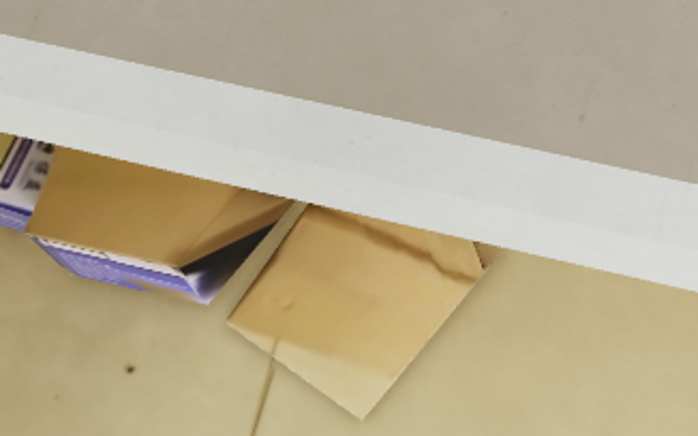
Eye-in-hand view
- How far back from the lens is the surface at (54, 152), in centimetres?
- 92 cm.
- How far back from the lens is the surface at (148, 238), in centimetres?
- 85 cm.
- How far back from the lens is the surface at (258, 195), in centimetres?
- 90 cm.
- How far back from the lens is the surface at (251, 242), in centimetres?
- 94 cm.
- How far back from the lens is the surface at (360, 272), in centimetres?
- 93 cm.
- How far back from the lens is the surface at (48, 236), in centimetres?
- 87 cm.
